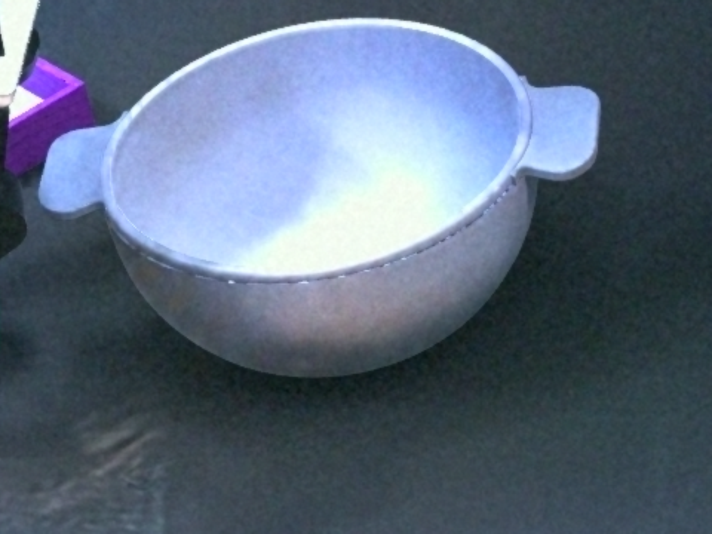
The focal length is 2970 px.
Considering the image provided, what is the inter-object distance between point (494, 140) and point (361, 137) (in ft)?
0.15

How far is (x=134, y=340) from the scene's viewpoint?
0.84m

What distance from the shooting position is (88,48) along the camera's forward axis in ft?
3.19

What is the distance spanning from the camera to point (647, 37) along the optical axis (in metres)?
0.92

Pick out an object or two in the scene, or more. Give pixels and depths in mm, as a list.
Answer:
- bowl (272, 223): 864 mm

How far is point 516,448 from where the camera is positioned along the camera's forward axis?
777 mm

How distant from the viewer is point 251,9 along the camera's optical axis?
97.4cm

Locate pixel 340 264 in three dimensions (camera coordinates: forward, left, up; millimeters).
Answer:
(762, 4, 1)

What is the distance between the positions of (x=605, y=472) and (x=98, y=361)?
0.16 meters

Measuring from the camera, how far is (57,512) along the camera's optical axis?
0.79 meters

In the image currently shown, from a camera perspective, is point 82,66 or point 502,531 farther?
point 82,66

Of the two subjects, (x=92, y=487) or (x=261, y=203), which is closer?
(x=92, y=487)

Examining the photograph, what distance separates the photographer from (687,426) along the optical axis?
2.537 ft

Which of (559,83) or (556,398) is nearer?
(556,398)

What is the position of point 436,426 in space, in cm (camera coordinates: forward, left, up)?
(79.0, -2.2, -4.2)

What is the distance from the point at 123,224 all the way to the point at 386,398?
0.279 feet

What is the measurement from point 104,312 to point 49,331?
1.7 cm

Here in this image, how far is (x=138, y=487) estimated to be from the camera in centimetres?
79.0
